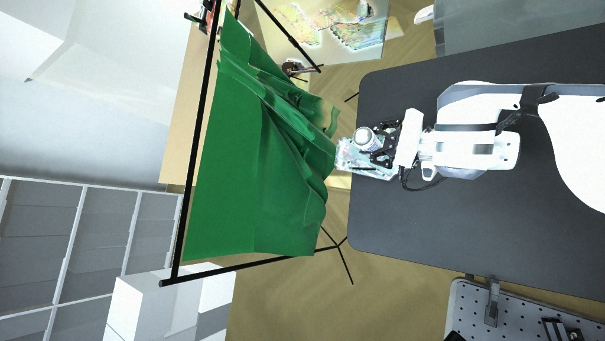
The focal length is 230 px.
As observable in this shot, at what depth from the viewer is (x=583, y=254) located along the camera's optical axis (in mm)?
541

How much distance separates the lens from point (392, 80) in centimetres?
86.6

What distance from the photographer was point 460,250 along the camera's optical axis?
26.13 inches

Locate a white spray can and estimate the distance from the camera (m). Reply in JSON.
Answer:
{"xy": [370, 142], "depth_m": 0.644}

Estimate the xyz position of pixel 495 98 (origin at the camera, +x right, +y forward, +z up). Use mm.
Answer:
(296, 354, 110)

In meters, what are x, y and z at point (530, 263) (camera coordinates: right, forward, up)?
(0.576, 0.585, -0.235)

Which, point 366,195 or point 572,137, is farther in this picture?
point 366,195

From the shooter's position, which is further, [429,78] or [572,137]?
[429,78]

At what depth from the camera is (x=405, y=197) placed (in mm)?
767

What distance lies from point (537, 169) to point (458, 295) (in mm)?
396

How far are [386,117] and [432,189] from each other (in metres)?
0.299

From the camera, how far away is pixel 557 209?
0.577 metres

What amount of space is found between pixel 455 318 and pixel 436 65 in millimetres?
778

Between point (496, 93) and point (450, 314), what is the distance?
0.607m

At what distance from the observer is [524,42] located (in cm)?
67.5

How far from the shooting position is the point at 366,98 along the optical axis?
0.907m

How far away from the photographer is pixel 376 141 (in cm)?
66.8
